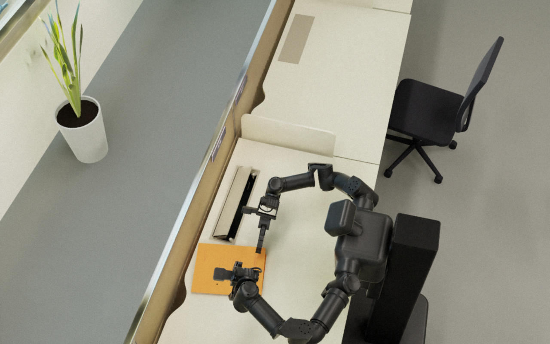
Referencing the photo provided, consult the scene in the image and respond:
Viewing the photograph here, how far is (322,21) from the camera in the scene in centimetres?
417.5

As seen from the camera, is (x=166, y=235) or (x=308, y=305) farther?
(x=166, y=235)

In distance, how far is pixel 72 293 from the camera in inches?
147.07

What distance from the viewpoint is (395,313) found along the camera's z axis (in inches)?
112.78

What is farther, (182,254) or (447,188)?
(447,188)

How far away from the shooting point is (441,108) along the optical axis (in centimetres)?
403.3

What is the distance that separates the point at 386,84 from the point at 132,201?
188.9cm

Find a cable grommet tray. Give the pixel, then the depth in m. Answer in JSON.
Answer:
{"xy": [223, 237], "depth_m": 3.093}

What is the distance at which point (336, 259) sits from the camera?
251.2 centimetres

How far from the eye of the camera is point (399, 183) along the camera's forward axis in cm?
424.1

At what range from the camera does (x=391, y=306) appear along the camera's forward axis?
2822 millimetres

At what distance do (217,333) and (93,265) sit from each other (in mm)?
1404

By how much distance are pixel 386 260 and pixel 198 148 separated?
7.526 feet

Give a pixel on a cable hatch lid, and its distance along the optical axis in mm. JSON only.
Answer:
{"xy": [241, 172], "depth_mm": 3340}

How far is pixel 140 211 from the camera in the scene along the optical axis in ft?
13.475

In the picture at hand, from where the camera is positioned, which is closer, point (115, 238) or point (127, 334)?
point (127, 334)

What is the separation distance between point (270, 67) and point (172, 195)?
1119mm

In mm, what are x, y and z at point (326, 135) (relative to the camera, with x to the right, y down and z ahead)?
(282, -202, 3292)

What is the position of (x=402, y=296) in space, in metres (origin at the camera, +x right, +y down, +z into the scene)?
(0.577, 0.561, 2.716)
